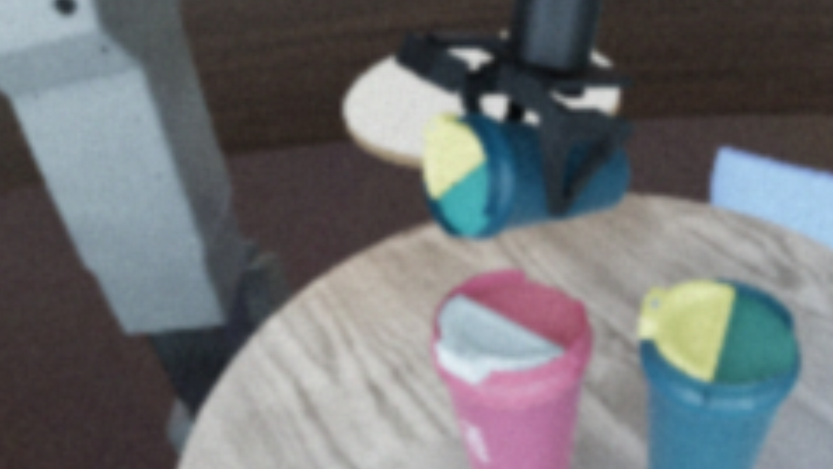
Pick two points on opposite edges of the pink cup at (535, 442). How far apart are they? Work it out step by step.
Real size ≈ 6.2 cm
Opposite edges: (465, 450), (573, 439)
Size in pixels = √((573 − 465)² + (450 − 439)²) = 109 px
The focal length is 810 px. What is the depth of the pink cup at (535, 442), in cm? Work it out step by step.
Depth = focal length × real size / size in pixels = 810 × 6.2 / 109 = 46.1 cm
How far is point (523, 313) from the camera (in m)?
0.437
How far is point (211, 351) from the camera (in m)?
1.126
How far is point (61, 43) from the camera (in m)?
0.713
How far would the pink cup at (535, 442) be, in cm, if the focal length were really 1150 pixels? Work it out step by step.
Depth = focal length × real size / size in pixels = 1150 × 6.2 / 109 = 65.4 cm
